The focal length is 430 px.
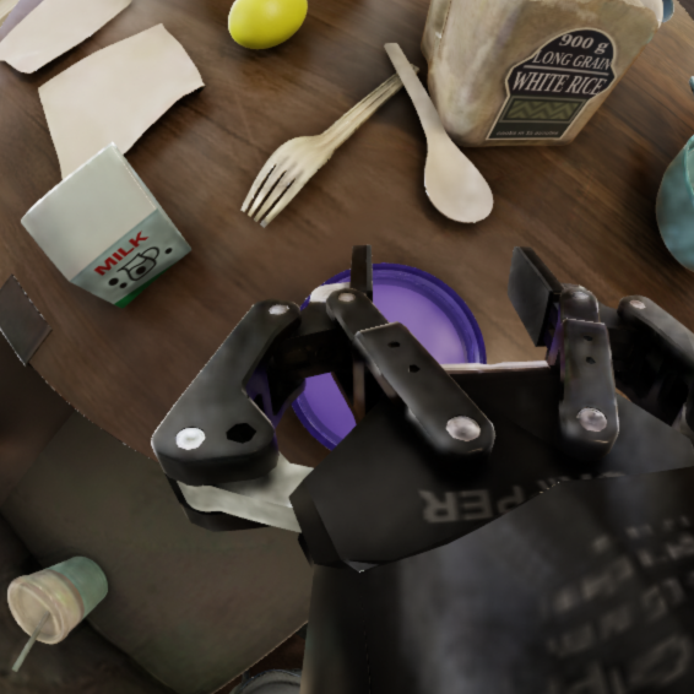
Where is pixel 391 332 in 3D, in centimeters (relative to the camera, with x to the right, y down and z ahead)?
(1.0, -0.3, 9.7)

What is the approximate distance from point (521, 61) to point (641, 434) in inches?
6.66

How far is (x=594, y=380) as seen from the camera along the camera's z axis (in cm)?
8.0

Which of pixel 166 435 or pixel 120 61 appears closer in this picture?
pixel 166 435

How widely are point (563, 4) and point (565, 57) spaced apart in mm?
34

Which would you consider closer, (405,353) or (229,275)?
(405,353)

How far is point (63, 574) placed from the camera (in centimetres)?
66.3

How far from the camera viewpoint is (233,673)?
0.779 m

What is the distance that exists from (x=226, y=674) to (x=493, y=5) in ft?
3.776

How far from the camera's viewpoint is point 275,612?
2.648 feet

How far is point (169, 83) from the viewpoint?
0.736ft

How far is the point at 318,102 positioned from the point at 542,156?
5.78 inches

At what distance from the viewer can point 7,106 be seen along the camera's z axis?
0.229 m

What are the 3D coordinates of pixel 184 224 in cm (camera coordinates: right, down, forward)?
(-9.0, -6.4, 21.9)

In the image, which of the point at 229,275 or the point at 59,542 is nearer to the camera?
the point at 229,275

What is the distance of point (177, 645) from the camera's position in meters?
0.779

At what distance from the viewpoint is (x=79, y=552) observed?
0.797m
